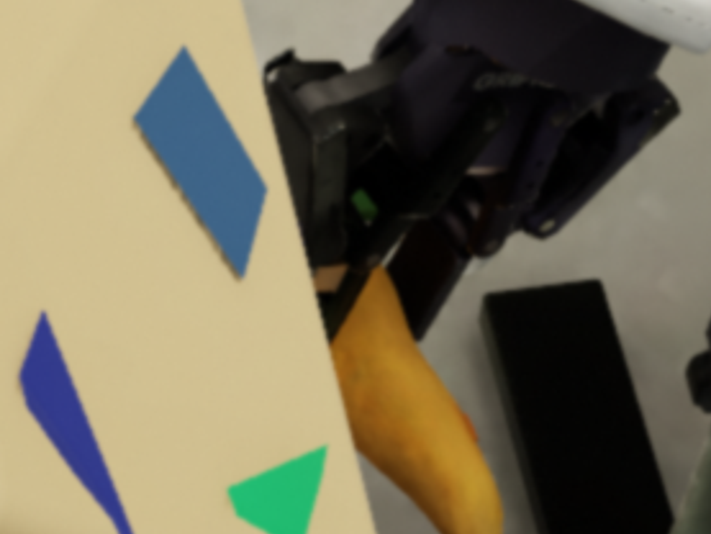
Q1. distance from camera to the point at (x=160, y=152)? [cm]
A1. 55.7 centimeters

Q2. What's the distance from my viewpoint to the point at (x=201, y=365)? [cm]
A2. 53.4 centimeters

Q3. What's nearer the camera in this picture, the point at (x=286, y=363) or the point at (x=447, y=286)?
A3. The point at (x=286, y=363)

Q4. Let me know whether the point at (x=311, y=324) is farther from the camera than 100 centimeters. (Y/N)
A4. N

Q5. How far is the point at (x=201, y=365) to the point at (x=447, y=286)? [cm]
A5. 46.3 centimeters

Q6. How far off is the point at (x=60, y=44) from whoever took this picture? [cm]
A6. 55.3 centimeters

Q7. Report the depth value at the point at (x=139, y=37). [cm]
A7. 57.4 centimeters

